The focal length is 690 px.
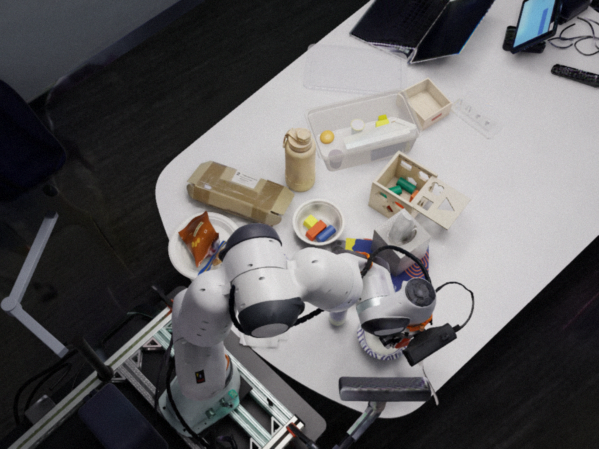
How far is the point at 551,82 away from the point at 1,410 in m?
2.33

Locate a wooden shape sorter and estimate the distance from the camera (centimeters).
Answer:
(433, 214), 197.0 centimeters

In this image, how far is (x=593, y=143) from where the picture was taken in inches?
88.26

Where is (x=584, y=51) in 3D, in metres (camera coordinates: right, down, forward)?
(1.002, -0.609, 2.422)

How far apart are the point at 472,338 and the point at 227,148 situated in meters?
0.96

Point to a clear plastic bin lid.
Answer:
[324,75]

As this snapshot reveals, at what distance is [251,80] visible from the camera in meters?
3.34

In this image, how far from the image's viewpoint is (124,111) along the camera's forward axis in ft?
10.68

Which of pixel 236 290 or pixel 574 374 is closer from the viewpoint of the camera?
pixel 236 290

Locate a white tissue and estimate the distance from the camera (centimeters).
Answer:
[404,224], 183.4 centimeters

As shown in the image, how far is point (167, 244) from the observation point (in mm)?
2934

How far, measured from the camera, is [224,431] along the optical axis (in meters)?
1.81

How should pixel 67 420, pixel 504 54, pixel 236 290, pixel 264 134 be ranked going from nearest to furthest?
pixel 236 290, pixel 67 420, pixel 264 134, pixel 504 54

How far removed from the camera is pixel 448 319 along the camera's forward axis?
196.3 centimetres

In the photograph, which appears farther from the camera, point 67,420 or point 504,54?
point 504,54

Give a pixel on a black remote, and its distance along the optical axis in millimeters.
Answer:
[587, 77], 2338 millimeters

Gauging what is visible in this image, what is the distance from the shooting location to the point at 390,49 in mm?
2411

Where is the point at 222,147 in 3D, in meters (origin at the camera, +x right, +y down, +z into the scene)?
(-0.249, -0.251, 2.235)

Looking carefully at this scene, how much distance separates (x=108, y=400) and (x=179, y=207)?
2.164 ft

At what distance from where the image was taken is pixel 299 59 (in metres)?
2.40

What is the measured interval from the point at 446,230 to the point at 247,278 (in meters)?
1.01

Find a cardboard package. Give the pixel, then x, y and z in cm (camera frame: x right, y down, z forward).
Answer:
[259,202], at (-11.9, -6.5, 205.5)
